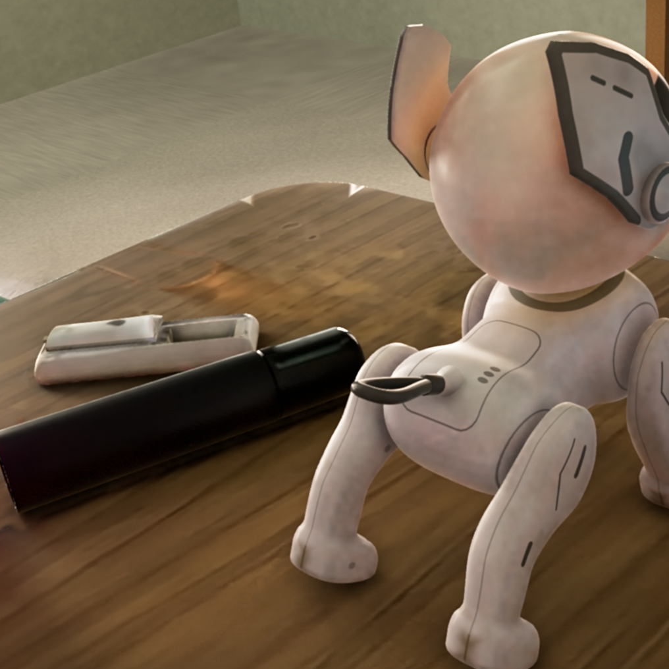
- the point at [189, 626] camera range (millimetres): 448
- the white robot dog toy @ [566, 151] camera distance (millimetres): 359
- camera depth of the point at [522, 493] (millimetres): 386
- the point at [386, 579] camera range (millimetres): 458
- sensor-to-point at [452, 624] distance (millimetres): 395
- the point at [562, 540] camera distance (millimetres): 466
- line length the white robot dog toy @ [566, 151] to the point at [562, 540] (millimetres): 180
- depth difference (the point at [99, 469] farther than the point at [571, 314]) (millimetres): 93
